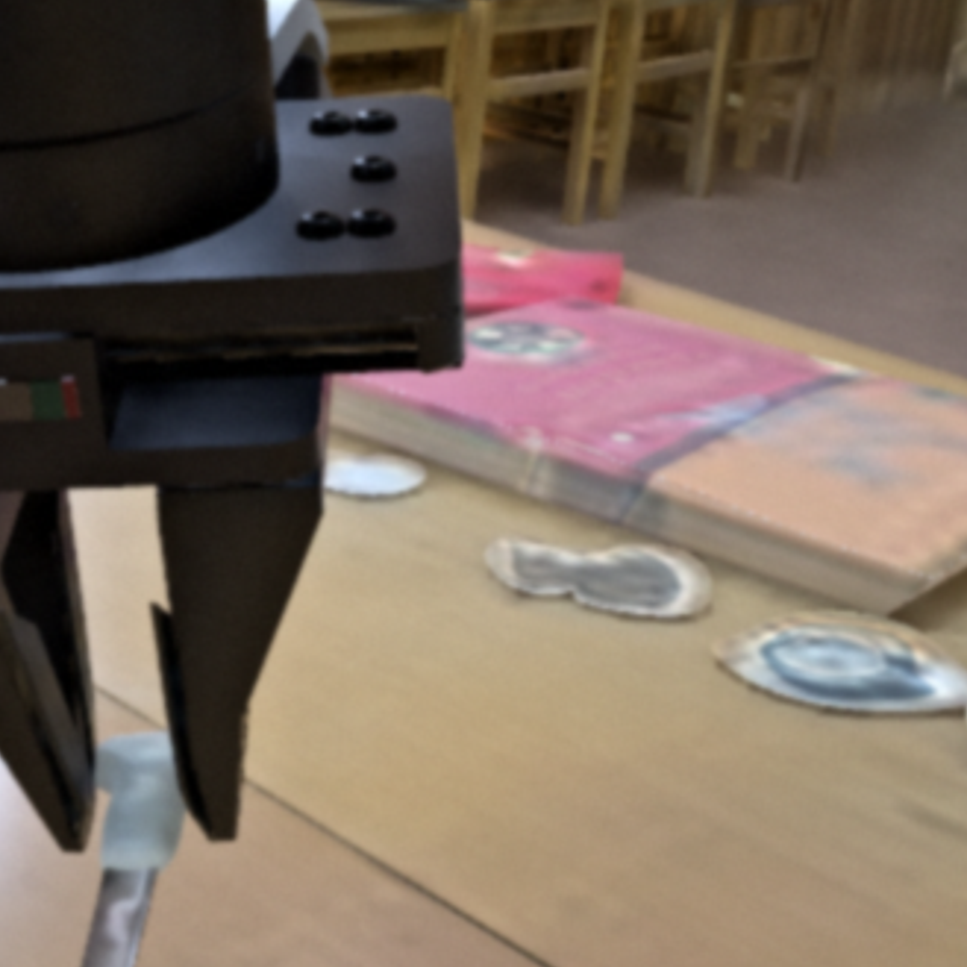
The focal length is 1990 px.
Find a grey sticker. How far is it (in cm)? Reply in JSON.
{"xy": [645, 568], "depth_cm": 59.2}
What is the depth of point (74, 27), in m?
0.218
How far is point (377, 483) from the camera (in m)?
0.641
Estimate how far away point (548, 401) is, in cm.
66.7
